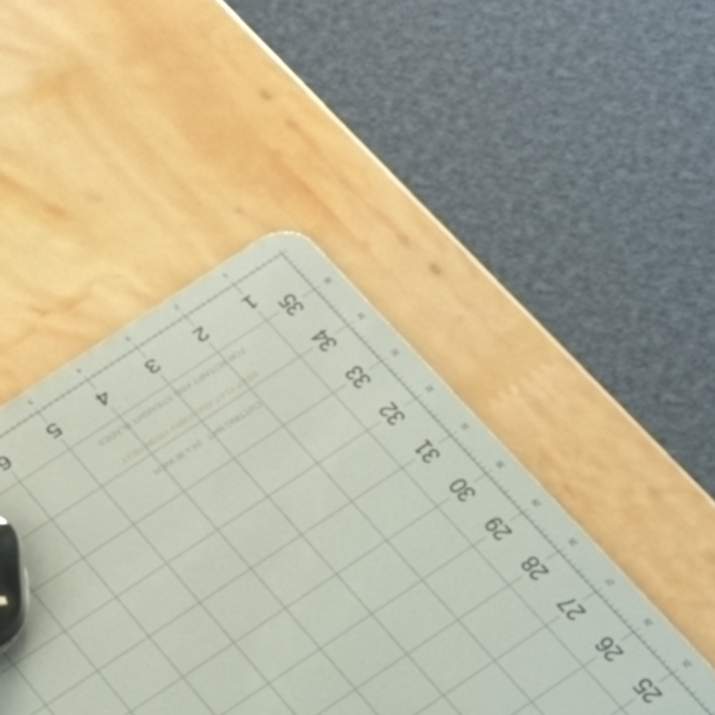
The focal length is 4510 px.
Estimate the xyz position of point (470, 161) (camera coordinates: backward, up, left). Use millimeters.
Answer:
(-2915, 127, -73)

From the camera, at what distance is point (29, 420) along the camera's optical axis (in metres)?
1.909

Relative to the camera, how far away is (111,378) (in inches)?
75.41

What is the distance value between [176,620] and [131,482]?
2.93 inches

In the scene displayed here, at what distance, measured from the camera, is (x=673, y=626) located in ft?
5.893

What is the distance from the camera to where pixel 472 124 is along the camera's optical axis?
293.3 cm

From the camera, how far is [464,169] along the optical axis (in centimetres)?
291.2

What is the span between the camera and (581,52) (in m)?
2.954

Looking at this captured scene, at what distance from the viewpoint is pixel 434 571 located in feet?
6.004

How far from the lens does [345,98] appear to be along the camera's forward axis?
2.964m

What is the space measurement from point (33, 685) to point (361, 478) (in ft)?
0.528

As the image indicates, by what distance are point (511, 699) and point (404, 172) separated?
3.805ft

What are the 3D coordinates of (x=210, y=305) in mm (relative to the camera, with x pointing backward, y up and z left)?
(-1930, 22, 63)

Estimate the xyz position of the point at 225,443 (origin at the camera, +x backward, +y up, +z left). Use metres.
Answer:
(-1.885, -0.036, 0.055)

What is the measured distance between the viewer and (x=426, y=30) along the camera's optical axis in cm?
298.7
